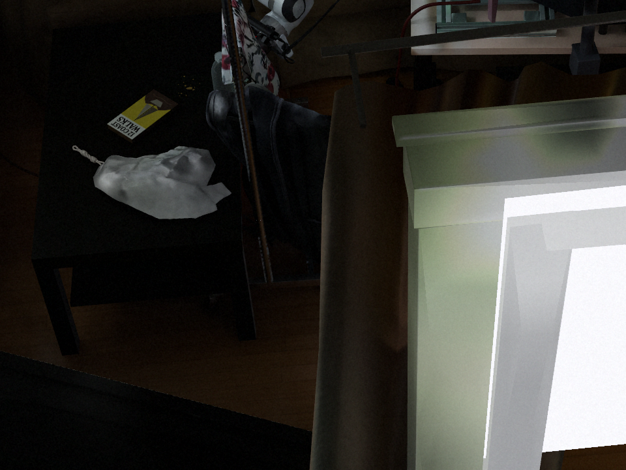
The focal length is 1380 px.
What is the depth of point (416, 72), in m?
4.042
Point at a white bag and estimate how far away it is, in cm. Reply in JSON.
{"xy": [139, 179], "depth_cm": 371.0}
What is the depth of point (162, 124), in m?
3.958
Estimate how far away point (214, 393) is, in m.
3.897
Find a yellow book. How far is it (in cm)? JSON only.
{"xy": [157, 104], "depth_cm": 398.3}
